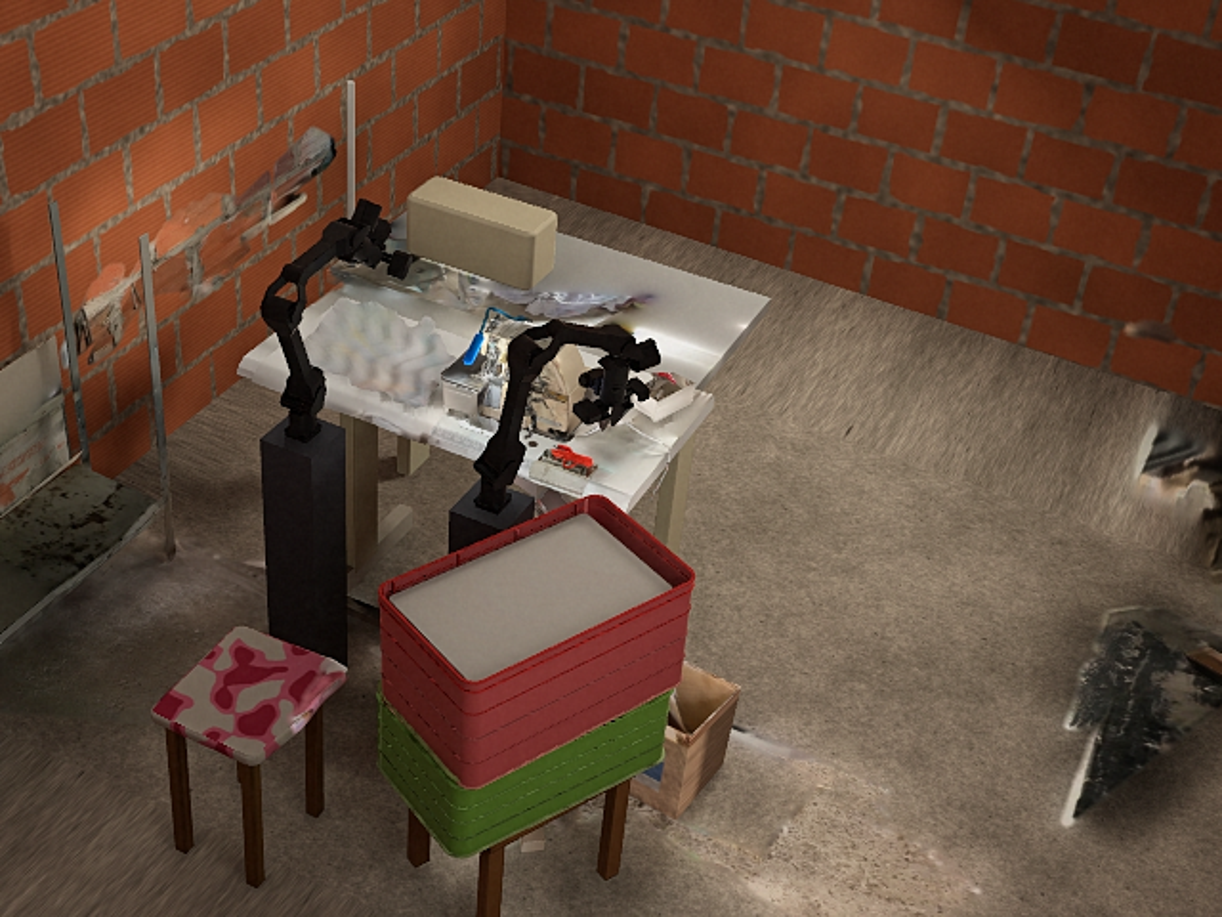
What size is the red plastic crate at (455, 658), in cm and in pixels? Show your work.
Physical size ≈ 66.9 cm
Edges: (393, 705), (679, 557)
Size in pixels = √((679 - 393)² + (705 - 557)²) = 322 px
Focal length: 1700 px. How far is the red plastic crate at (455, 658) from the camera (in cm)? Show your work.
Depth = focal length × physical size / size in pixels = 1700 × 66.9 / 322 = 353.2 cm
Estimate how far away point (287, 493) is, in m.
3.952
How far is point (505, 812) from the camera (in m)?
3.545
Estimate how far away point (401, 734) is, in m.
3.562
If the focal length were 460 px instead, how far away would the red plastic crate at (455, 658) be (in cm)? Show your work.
Depth = focal length × physical size / size in pixels = 460 × 66.9 / 322 = 95.6 cm
